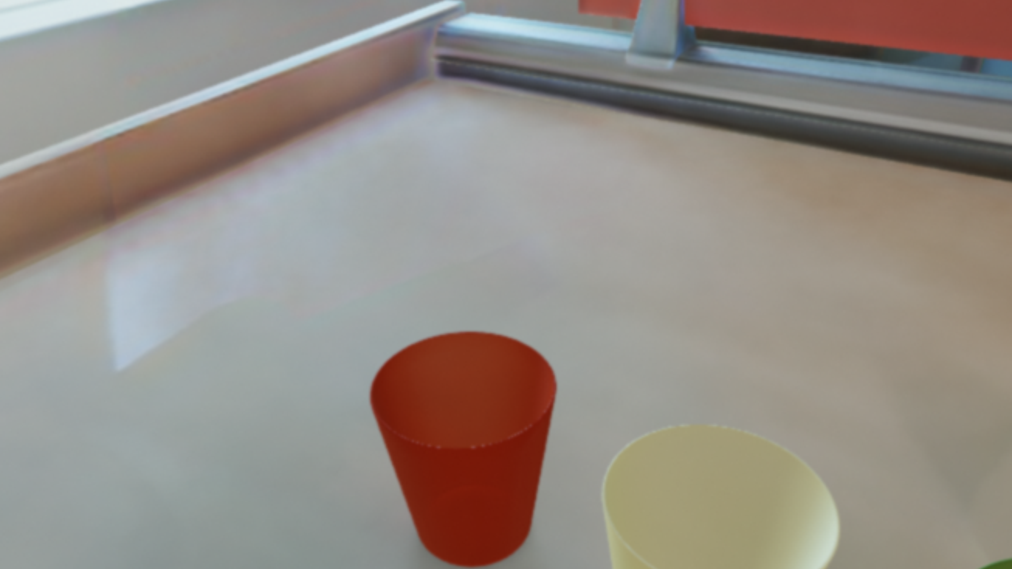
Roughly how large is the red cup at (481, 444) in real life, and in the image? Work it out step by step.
True span ≈ 10.0 cm
Edges: (442, 334), (519, 547)
Span in the image = √((519 - 442)² + (547 - 334)²) = 226 px
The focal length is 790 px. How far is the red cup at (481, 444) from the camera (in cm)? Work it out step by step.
Distance from the camera = focal length × true span / span in the image = 790 × 10.0 / 226 = 35.0 cm
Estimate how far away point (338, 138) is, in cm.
78.9
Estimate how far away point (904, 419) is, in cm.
41.2
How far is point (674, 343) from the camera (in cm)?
47.8
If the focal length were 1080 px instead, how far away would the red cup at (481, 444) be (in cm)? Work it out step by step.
Distance from the camera = focal length × true span / span in the image = 1080 × 10.0 / 226 = 47.8 cm
